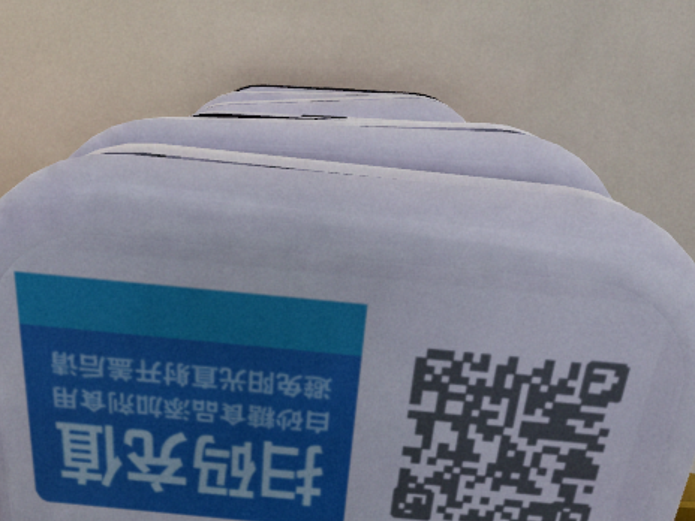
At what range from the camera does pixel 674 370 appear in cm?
4.6

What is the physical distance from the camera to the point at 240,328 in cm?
4.6

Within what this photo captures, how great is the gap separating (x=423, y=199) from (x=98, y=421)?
3.0 cm

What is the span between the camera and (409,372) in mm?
47

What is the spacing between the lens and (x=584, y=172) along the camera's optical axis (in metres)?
0.060

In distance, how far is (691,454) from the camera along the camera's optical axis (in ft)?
0.161

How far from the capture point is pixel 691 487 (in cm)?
7.5

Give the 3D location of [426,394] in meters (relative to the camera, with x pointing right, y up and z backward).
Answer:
(0.006, -0.010, -0.047)

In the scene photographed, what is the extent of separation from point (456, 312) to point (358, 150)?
21 mm

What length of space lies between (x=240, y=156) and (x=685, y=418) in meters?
0.039

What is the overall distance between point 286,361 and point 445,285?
0.013m

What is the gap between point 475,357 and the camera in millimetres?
46

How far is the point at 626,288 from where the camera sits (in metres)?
0.044

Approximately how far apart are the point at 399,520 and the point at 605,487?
1.6 centimetres

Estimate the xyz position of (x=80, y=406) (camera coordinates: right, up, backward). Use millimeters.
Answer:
(-20, -11, -48)

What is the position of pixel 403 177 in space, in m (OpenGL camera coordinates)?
(0.004, 0.007, -0.050)

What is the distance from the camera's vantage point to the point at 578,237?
44 millimetres

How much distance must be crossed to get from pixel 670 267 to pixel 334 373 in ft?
0.081
